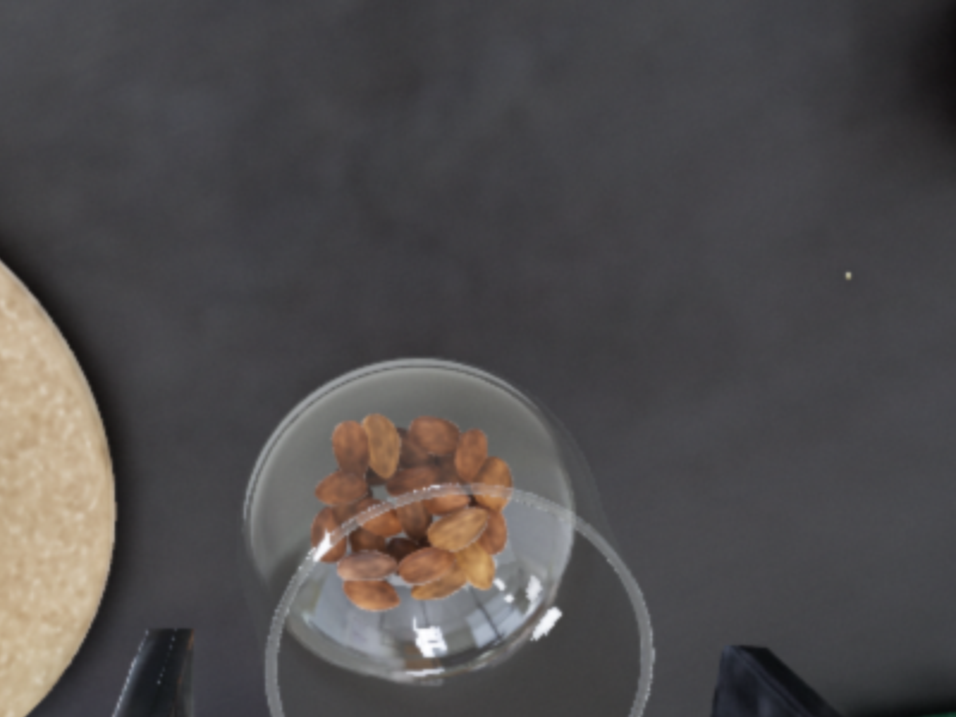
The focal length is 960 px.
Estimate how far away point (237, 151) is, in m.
0.252
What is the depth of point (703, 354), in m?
0.269
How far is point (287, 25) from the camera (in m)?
0.246
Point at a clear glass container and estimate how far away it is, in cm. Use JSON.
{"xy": [570, 608], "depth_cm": 24.5}
